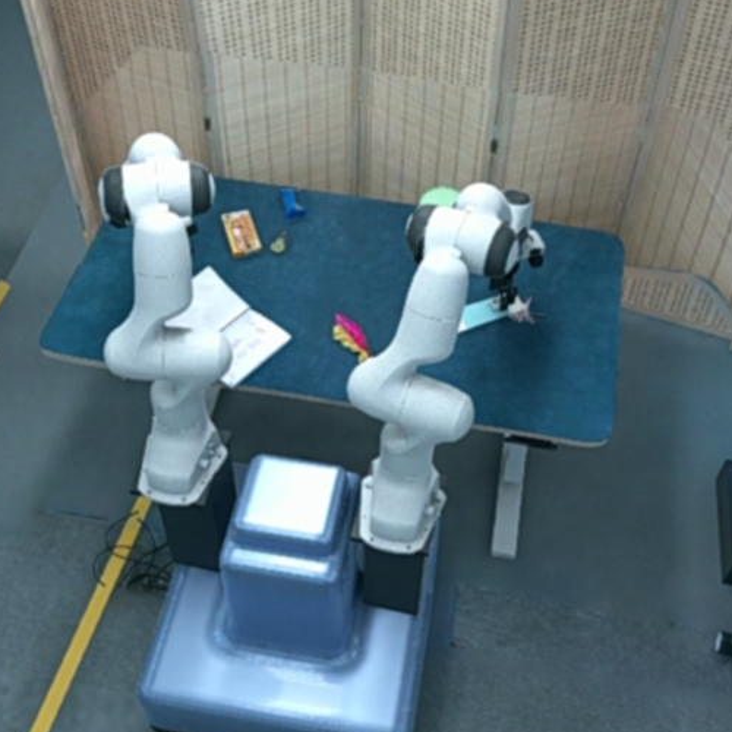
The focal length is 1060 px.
How far away does the yellow food box at (236, 236) sit from the point where this was shot? (in feet) Roughly is fine. Answer in a sentence.
The depth is 9 feet.
How far away does the blue snack packet at (293, 199) sit from the point where this was shot? (in feet) Roughly is fine. Answer in a sentence.
The depth is 10 feet.
How far away does the tasseled blue card at (473, 314) sit from the point where this was shot? (in feet) Roughly is fine. Answer in a sentence.
The depth is 9 feet.
How far away does the spot at (475, 262) sit from the point where this was shot? (in feet) Roughly is fine. Answer in a sentence.
The depth is 7 feet.
How far away does the spot at (701, 148) sit from the point where this was shot? (in feet) Roughly is fine. Answer in a sentence.
The depth is 10 feet.
How far away does the spot at (347, 145) sit from the point where this was shot? (in feet) Roughly is fine. Answer in a sentence.
The depth is 11 feet.
closest to cam between the spot at (374, 176) and the spot at (376, 224)? Answer in a sentence.
The closer one is the spot at (376, 224).
Find the distance between the spot at (615, 122) and the camera. (in feet) Roughly is fine. Tell me briefly.
Roughly 10 feet.
